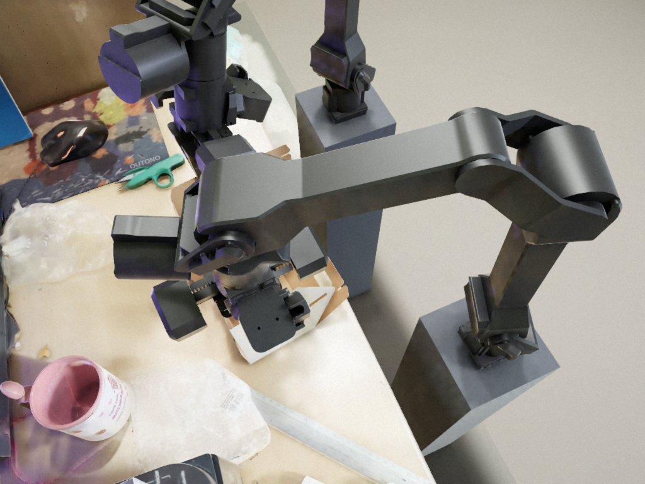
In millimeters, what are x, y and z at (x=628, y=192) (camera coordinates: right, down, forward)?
(1032, -166, 1705)

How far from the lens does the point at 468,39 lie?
2087 mm

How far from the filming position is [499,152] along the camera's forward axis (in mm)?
321

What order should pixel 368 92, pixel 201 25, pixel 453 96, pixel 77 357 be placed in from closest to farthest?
1. pixel 201 25
2. pixel 77 357
3. pixel 368 92
4. pixel 453 96

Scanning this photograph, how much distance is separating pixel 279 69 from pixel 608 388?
5.190 feet

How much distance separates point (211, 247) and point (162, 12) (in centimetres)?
25.2

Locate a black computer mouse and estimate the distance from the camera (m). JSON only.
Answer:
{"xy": [67, 141], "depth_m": 0.851}

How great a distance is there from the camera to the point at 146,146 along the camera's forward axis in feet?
2.90

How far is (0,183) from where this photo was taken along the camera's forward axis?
2.787ft

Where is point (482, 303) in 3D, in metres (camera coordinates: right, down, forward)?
(0.179, 0.069, 0.568)

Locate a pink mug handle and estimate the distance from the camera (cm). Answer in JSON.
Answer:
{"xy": [12, 388], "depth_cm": 56.5}

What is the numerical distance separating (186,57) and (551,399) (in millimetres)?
1319

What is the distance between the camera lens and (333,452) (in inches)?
25.01

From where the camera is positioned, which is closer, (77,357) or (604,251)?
(77,357)

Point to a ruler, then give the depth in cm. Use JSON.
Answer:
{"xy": [285, 424], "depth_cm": 65.2}

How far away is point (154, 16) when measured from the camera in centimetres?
47.5

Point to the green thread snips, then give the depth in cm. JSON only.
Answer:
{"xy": [171, 164], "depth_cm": 84.8}

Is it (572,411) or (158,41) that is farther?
(572,411)

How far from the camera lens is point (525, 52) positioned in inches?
80.42

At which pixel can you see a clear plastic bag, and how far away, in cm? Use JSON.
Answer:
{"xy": [61, 243], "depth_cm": 73.6}

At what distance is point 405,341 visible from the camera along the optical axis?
146.7cm

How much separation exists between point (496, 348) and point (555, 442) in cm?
93.2
